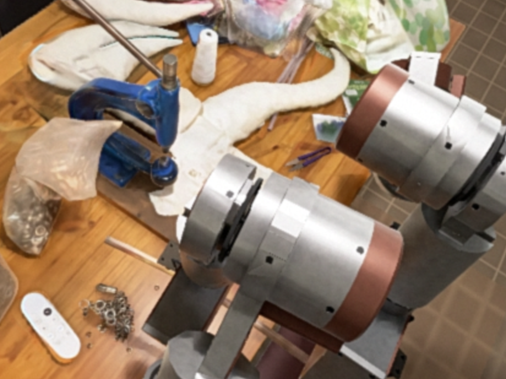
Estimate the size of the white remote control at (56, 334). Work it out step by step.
Physical size ≈ 12.2 cm
Opposite edges: (28, 294), (74, 359)
Size in pixels = sqrt((74 - 28)^2 + (359 - 294)^2) = 80 px
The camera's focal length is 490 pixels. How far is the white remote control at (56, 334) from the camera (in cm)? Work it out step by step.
Distance from the camera = focal length * physical size / size in pixels = 490 * 12.2 / 80 = 74.7 cm
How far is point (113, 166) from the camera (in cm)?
84.8
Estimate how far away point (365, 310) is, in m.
0.236
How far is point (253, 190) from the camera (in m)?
0.259
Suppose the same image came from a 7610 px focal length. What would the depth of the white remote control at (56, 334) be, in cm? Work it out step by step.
Distance from the camera = focal length * physical size / size in pixels = 7610 * 12.2 / 80 = 1160.5 cm
